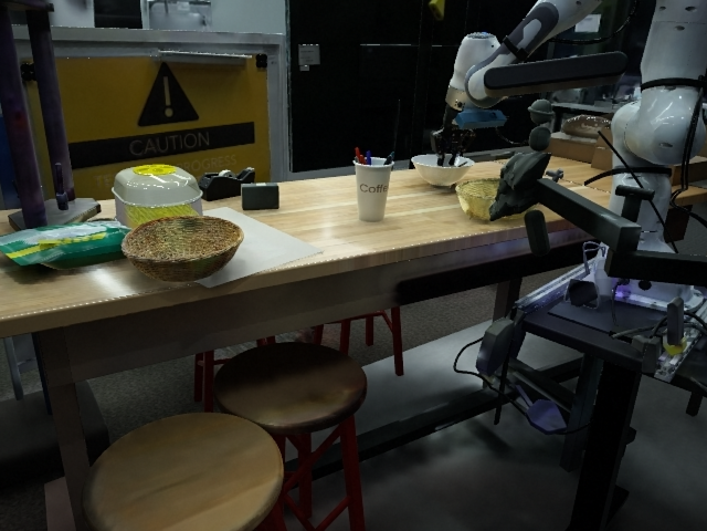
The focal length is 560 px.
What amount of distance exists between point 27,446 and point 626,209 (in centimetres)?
183.1

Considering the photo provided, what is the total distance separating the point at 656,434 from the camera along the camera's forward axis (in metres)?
2.094

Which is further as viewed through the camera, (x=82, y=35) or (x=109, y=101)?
(x=109, y=101)

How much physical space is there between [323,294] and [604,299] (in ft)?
1.851

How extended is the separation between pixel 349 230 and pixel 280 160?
1.319 meters

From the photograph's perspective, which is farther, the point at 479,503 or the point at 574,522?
the point at 479,503

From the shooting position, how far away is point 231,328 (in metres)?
1.048

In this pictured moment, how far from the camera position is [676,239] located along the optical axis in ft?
5.625

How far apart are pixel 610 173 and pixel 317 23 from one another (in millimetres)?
1607

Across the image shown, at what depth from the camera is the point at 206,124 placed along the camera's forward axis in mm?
2139

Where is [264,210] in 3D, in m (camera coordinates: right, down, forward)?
(-0.214, -0.131, 1.338)

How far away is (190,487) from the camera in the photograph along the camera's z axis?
91.8 cm

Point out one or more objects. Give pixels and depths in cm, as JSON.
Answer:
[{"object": "container lid", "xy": [148, 188], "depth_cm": 109.3}, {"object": "white cup", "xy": [368, 191], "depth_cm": 124.7}, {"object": "dark box", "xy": [264, 197], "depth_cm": 132.8}, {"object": "wooden stool", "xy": [304, 388], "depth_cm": 121.5}, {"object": "green packet", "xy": [106, 237], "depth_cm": 99.7}, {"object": "wicker basket", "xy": [196, 231], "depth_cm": 106.3}]

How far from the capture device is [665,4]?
1.034 meters

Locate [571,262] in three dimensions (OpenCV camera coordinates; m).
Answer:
(0.575, -0.007, 1.498)

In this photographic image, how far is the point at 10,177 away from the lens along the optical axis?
155.2 centimetres

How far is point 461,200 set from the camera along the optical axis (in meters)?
1.317

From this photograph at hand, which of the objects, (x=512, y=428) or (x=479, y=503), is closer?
(x=479, y=503)
